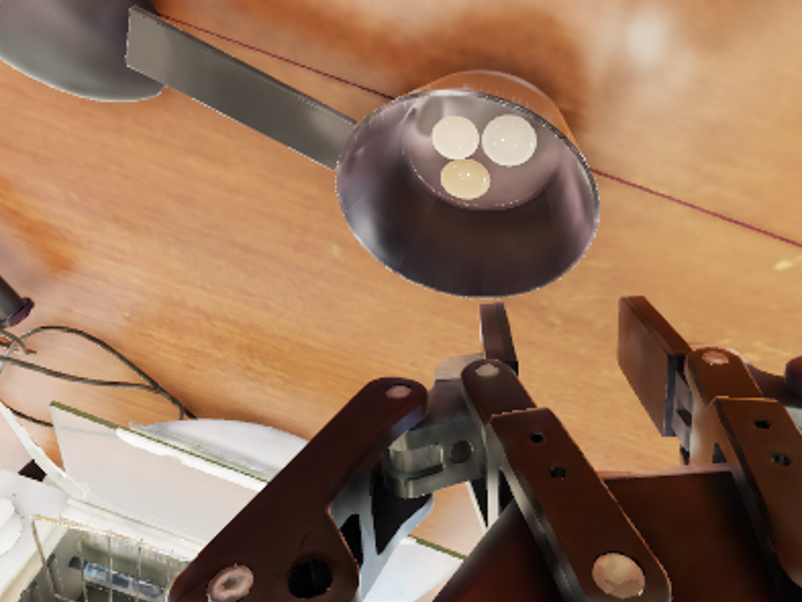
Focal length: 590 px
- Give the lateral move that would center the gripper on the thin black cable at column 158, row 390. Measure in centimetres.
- Left: 20.9cm.
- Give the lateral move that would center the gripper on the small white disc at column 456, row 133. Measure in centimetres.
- Left: 2.7cm.
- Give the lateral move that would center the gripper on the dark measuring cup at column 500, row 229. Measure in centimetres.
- Left: 0.9cm.
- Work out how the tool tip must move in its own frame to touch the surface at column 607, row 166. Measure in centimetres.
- Right: 3.1cm, up: 3.6cm, forward: 7.0cm.
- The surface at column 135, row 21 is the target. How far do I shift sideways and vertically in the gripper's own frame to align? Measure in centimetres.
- Left: 12.9cm, up: 8.7cm.
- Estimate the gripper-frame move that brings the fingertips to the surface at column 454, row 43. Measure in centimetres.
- Left: 2.8cm, up: 8.1cm, forward: 6.5cm.
